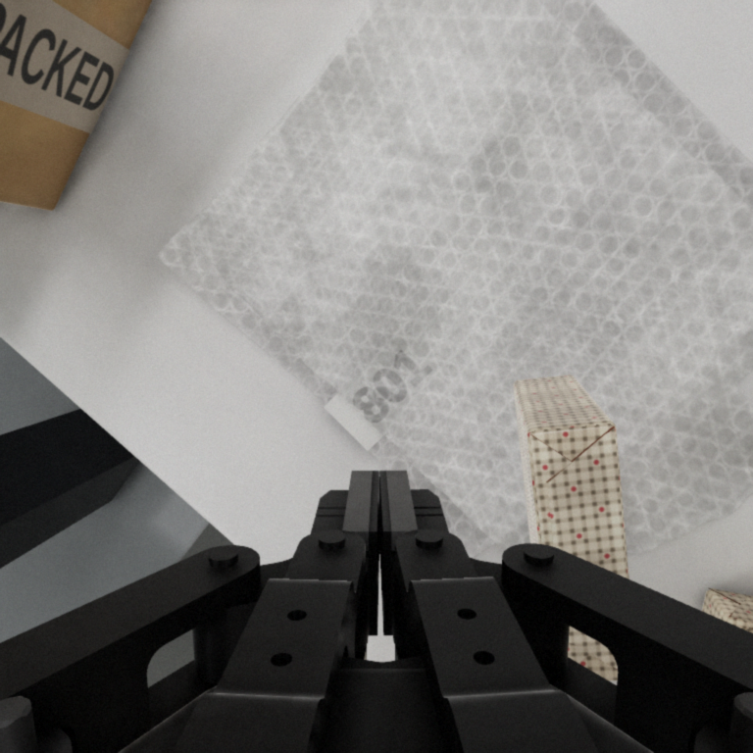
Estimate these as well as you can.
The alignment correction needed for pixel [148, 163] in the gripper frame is 13 cm left and 11 cm up.
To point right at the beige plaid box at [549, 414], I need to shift 7 cm right and 0 cm up.
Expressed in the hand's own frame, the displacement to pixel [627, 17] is 12 cm right, 17 cm up and 19 cm forward.
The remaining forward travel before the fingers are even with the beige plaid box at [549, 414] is 10 cm.
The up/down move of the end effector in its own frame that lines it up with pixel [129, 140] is 12 cm up.
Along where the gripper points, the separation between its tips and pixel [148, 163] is 23 cm.
